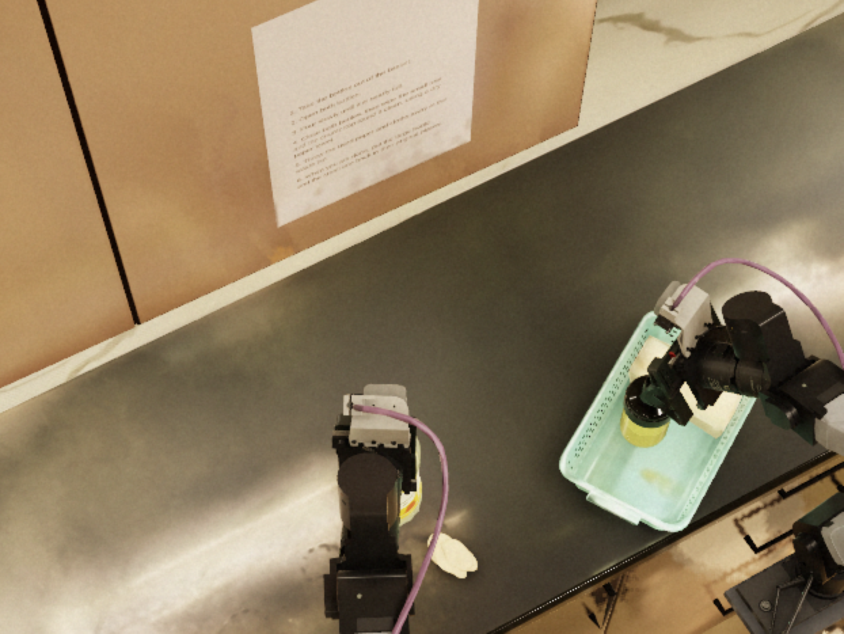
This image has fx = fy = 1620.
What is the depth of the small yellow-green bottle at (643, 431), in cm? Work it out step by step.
True span ~ 5.7 cm
Edge pixels: (620, 424), (663, 437)
Span in the image = sqrt((663 - 620)**2 + (437 - 424)**2) = 45 px
Depth = focal length * true span / span in the image = 1620 * 5.7 / 45 = 205.2 cm
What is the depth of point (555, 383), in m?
2.166
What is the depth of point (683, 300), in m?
1.873
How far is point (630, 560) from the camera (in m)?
2.041
